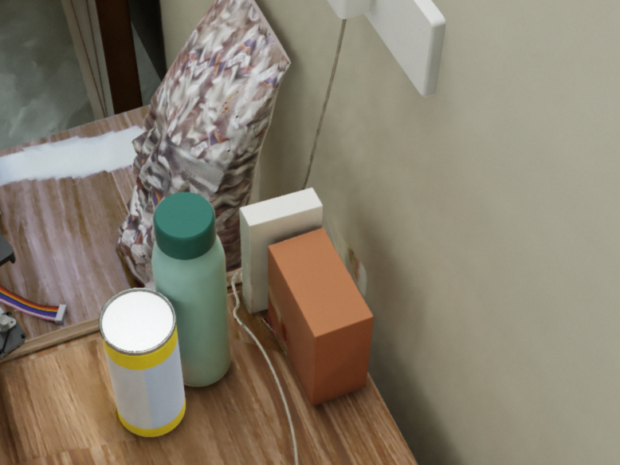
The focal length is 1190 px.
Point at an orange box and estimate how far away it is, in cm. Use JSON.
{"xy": [326, 340], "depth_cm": 91.7}
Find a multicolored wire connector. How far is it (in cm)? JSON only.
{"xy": [39, 312], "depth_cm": 129.4}
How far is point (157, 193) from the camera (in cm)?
116.7
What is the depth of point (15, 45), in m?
2.494
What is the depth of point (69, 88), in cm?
240.3
